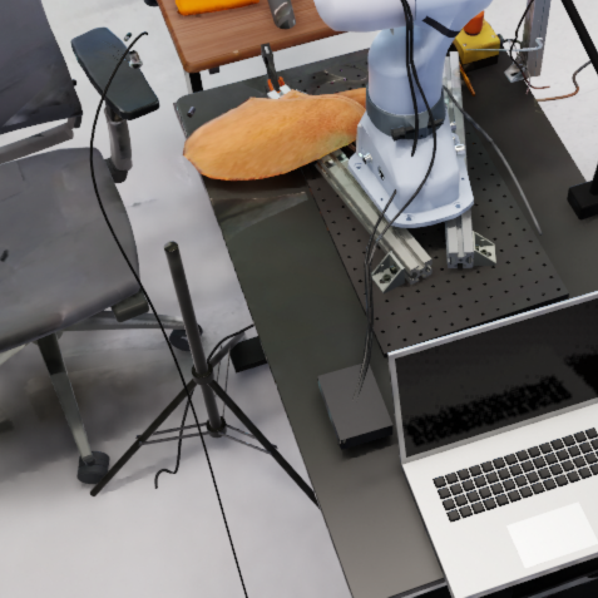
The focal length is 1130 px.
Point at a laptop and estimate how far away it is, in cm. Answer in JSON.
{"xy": [530, 398], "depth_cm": 156.3}
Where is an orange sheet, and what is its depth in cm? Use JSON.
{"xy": [263, 141], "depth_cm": 184.7}
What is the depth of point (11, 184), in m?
2.210
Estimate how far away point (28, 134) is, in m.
3.031
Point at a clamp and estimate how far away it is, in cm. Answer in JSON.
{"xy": [271, 73], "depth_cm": 199.2}
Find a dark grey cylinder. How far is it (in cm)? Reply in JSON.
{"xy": [280, 10], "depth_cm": 209.3}
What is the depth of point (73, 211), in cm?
216.5
